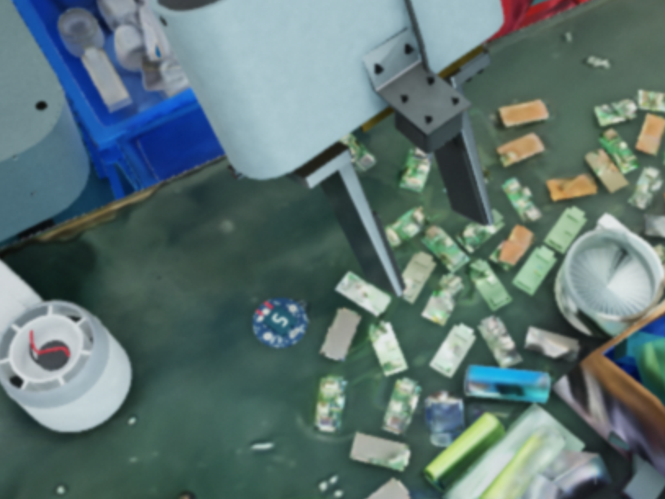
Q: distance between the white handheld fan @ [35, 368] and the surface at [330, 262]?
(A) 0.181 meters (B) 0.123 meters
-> (A) 0.181 meters
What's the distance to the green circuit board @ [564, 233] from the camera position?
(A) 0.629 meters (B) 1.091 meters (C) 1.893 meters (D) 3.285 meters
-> (A) 0.629 meters
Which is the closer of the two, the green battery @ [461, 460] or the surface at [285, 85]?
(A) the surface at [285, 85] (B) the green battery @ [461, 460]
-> (A) the surface at [285, 85]
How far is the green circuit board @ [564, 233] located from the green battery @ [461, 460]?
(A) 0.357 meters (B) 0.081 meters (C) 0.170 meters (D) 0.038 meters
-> (C) 0.170 meters
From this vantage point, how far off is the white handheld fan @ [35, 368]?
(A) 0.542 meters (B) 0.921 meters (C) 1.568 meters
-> (A) 0.542 meters
